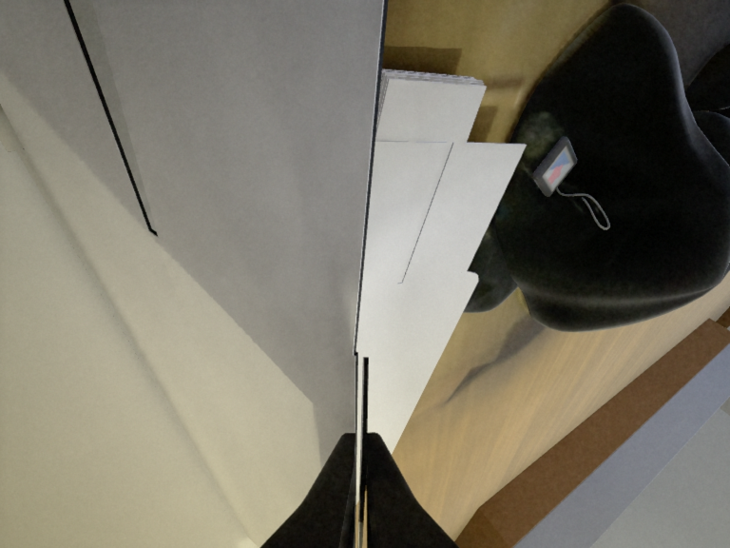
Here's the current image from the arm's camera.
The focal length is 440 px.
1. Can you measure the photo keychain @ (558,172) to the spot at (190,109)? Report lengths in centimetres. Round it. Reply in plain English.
The Euclidean distance from the photo keychain @ (558,172) to the spot at (190,109) measures 31 cm.
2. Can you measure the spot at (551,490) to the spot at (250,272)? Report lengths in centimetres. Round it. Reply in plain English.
The Euclidean distance from the spot at (551,490) to the spot at (250,272) measures 196 cm.
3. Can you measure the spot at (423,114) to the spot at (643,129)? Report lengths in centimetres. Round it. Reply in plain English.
The Euclidean distance from the spot at (423,114) to the spot at (643,129) measures 19 cm.
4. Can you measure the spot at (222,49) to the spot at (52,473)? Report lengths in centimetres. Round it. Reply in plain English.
The Euclidean distance from the spot at (222,49) to the spot at (52,473) measures 27 cm.
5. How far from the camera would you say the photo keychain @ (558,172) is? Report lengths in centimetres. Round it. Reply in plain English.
Seen from the camera, the photo keychain @ (558,172) lies at a depth of 33 cm.
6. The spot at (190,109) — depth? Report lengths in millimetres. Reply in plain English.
From the viewpoint of this photo, the spot at (190,109) is 79 mm away.
